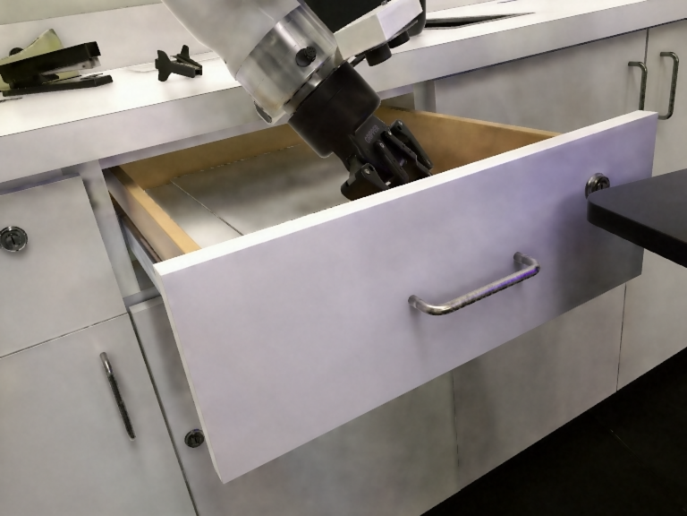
### What's the spatial distance between the black staple remover near (182, 64) and the black stapler near (30, 72)? Answer in millimeters. Just the number.
260

### Distance of the black staple remover near (182, 64) from the lens? Answer in millimeters. Just the number.
703

### Say the depth of the black stapler near (30, 72). Answer in millimeters. Just the number.
800

### Give the depth of the spot at pixel (199, 306) relative to the camera. Answer in millimeters. Just the number.
322

### So how far away from us is the spot at pixel (122, 173) in this picture? Answer in millimeters. Just the number.
621

